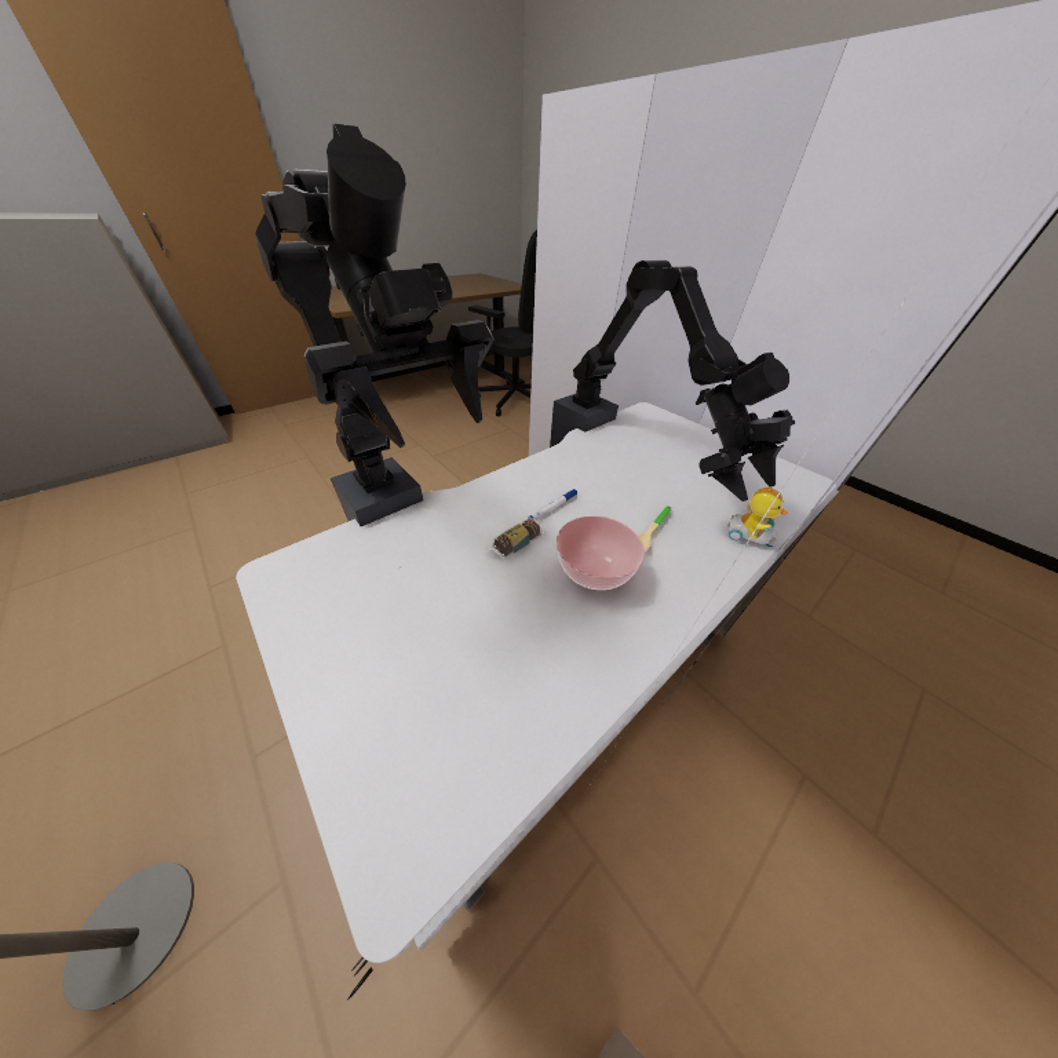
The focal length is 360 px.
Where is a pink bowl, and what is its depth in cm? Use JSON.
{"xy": [602, 551], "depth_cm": 67.4}
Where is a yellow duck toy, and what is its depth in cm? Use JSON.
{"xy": [761, 499], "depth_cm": 66.0}
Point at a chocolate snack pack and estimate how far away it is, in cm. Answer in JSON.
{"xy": [515, 535], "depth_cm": 67.1}
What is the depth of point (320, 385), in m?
0.33
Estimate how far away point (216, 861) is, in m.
0.89
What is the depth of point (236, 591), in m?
1.48
